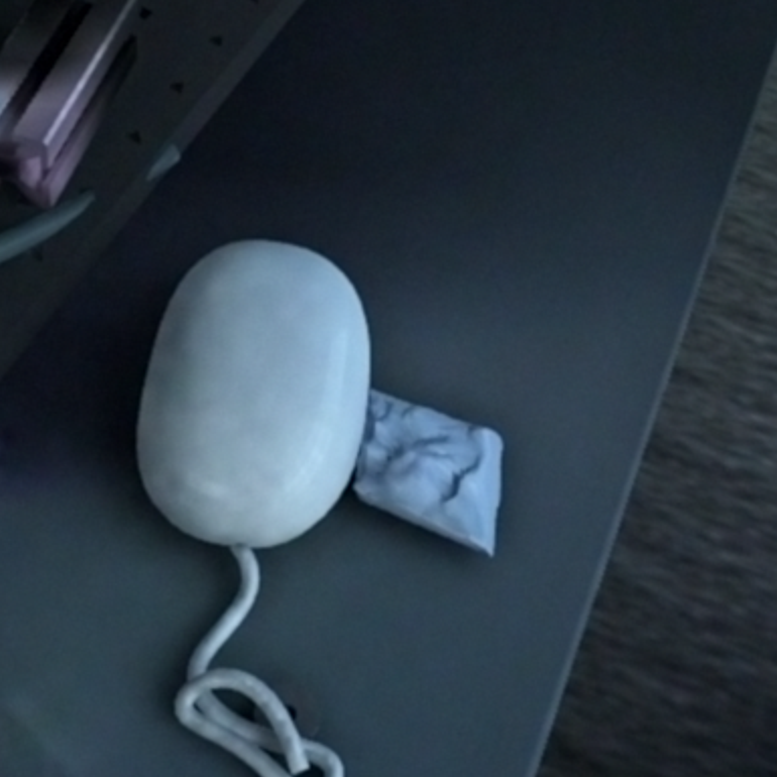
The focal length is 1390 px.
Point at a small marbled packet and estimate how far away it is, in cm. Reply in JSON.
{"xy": [436, 463], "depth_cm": 33.1}
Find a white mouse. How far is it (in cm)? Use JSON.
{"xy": [245, 398], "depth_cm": 31.6}
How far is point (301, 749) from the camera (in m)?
0.284
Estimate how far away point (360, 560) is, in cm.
32.5
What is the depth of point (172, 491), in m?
0.311
